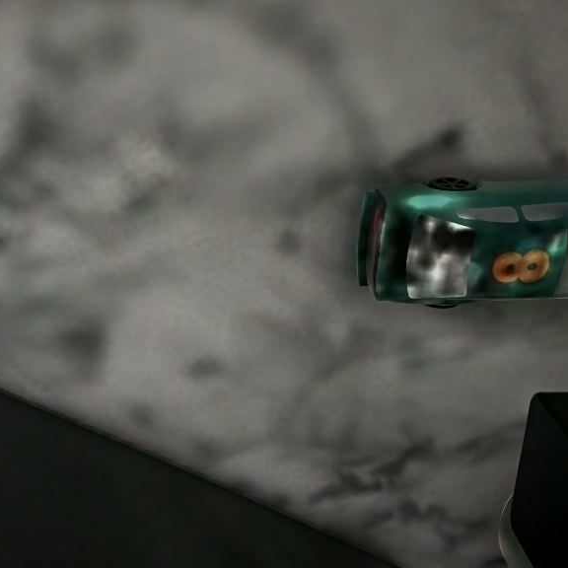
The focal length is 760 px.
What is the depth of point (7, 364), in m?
0.184
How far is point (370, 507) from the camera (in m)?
0.207
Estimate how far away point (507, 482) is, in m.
0.204
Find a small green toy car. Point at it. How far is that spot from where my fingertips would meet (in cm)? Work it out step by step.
Where the fingertips would meet: pixel (190, 402), depth ≈ 11.1 cm
Small green toy car: pixel (413, 229), depth ≈ 15.5 cm
Ahead = object depth - fingertip depth = 15.5 - 11.1 = 4.4 cm
Right of the fingertips ≈ 4.5 cm
Down from the fingertips ≈ -2.8 cm
Straight-line distance = sqrt(ahead^2 + right^2 + down^2) = sqrt(4.4^2 + 4.5^2 + (-2.8)^2) = 6.9 cm
